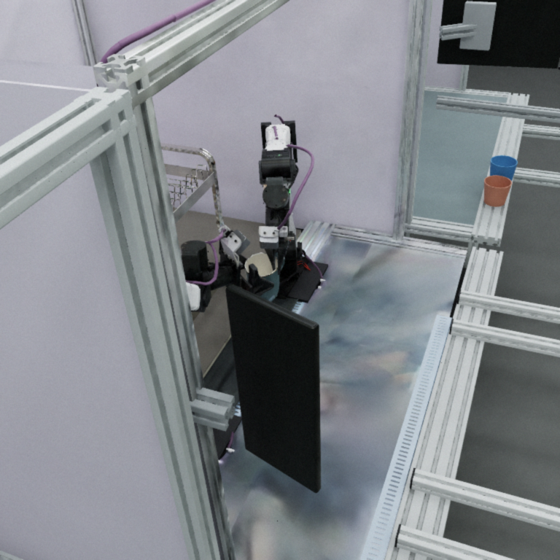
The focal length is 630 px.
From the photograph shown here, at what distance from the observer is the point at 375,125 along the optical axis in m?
1.797

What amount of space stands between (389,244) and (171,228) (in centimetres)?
142.0

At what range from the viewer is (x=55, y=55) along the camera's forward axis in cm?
188.6

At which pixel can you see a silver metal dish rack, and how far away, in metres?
(211, 179), 1.576 metres

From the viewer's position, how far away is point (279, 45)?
5.813 ft

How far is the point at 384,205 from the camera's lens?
193.6cm

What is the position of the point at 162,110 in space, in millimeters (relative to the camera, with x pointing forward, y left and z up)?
(2053, 381, 552)

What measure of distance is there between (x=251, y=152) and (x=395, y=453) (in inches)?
42.76

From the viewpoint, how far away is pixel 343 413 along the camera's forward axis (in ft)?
4.643

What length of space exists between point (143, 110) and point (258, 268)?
3.546ft

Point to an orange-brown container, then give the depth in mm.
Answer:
[494, 187], 2034 mm

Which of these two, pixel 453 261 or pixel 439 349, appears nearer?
pixel 439 349

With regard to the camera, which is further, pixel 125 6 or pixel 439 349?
pixel 125 6

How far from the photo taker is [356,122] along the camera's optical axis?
5.946 feet

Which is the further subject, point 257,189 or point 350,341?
point 257,189

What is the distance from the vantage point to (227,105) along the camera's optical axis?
6.394 ft

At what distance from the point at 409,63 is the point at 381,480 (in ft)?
3.414

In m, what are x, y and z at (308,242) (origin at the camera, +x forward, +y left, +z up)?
(1.966, -0.088, 0.117)

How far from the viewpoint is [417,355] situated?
155.2 centimetres
